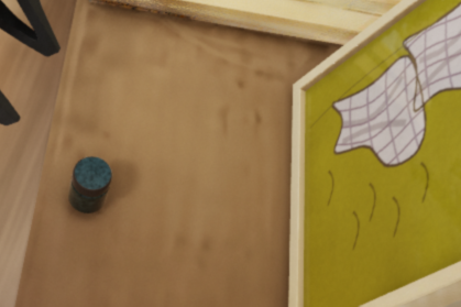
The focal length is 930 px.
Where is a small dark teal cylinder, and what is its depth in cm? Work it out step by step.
Pixel: (89, 168)
Edge pixels: (71, 176), (111, 176)
Apparent span = 111 - 71 = 40 px
Real span ≈ 2.6 cm
Distance from the camera = focal length · real span / apparent span = 930 · 2.6 / 40 = 60.5 cm
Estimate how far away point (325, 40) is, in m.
0.742
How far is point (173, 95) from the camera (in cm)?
68.8
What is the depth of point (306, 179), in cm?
65.0
